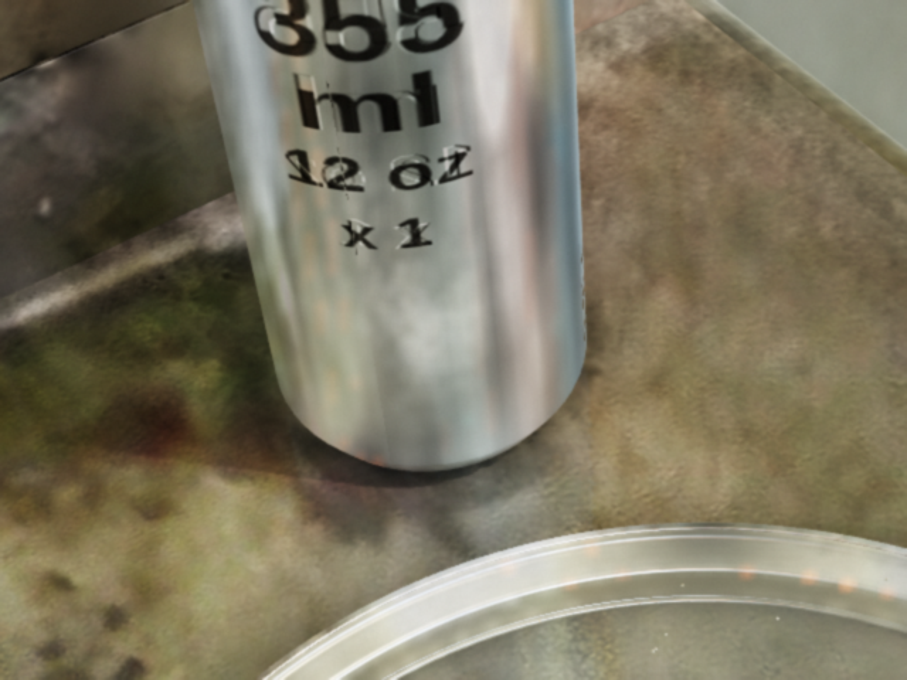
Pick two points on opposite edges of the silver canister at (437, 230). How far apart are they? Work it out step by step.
Real size ≈ 5.5 cm
Edges: (245, 238), (582, 225)
Size in the image = √((582 − 245)² + (238 − 225)²) = 337 px
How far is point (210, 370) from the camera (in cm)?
34.5
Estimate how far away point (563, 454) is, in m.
0.324
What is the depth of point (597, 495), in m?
0.317
